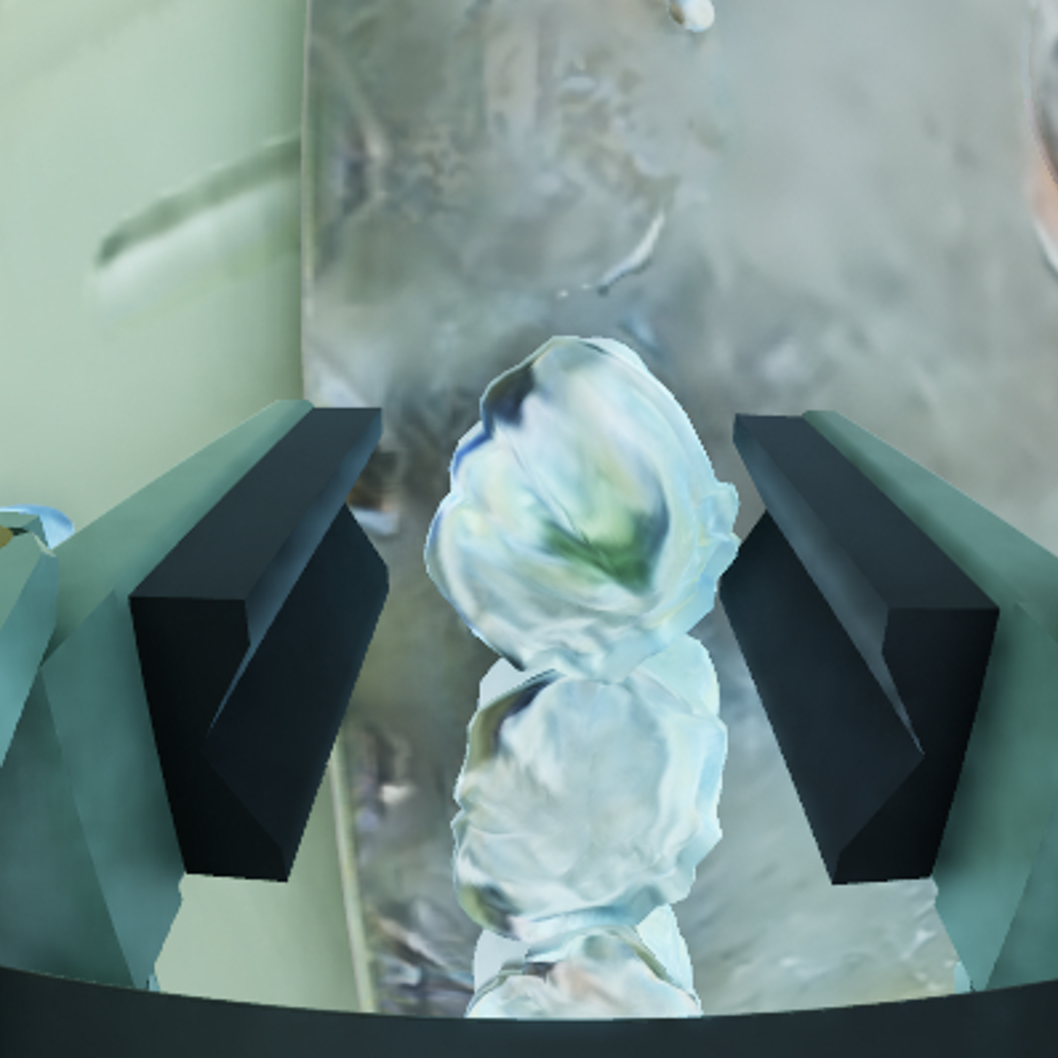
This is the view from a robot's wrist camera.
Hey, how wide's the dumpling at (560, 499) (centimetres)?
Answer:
~3.1 cm
